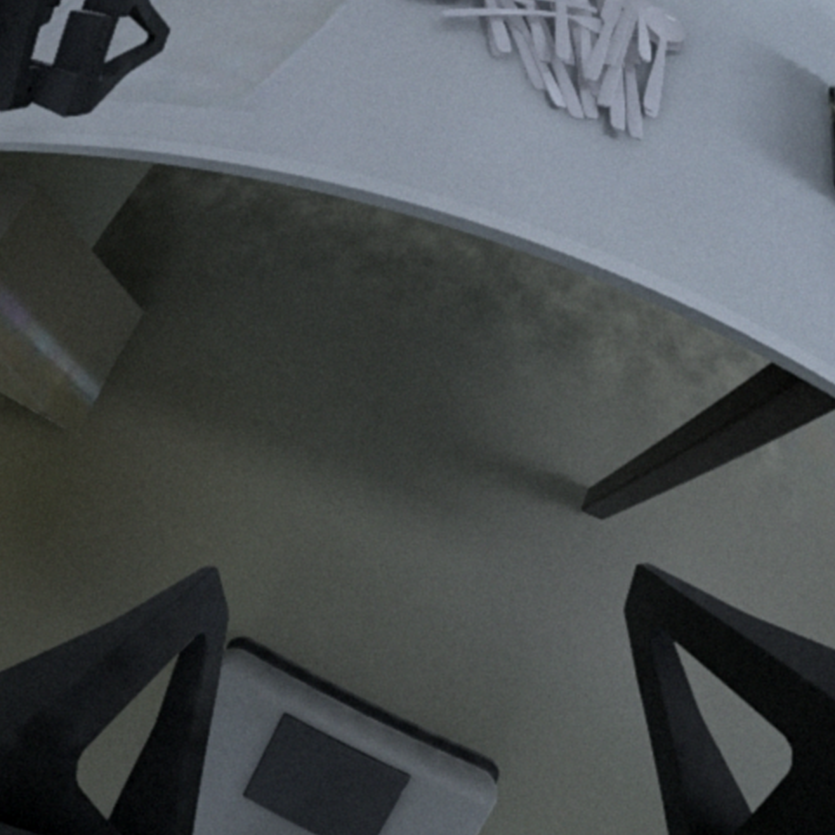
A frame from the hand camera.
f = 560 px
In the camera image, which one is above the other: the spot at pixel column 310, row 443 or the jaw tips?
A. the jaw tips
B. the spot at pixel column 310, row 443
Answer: B.
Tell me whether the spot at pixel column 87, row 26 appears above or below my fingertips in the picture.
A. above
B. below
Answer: A.
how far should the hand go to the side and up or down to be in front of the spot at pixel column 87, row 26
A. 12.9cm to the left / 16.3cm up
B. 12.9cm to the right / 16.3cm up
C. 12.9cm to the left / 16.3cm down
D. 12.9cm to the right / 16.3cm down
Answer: A.
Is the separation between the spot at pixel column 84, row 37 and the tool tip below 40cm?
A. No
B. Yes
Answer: B.
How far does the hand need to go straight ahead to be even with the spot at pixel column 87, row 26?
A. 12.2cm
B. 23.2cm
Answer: A.
